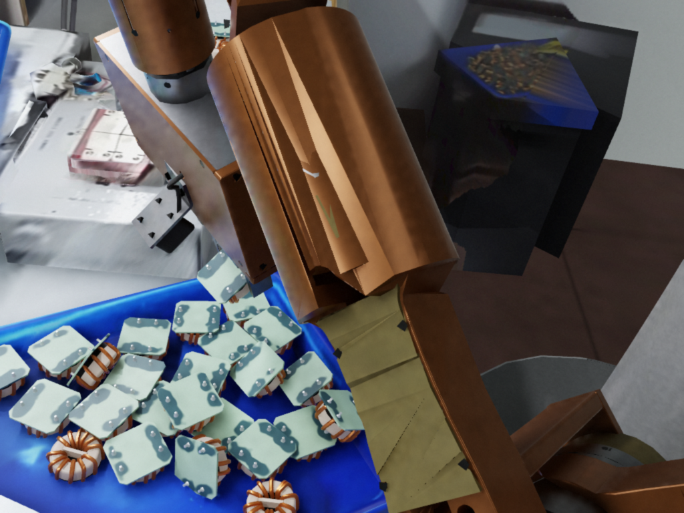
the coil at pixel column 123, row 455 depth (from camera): 45.4 cm
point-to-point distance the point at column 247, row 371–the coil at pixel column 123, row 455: 10.6 cm
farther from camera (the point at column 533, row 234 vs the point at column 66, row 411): the point at column 533, row 234
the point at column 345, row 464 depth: 48.3 cm
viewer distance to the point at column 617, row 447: 29.8 cm
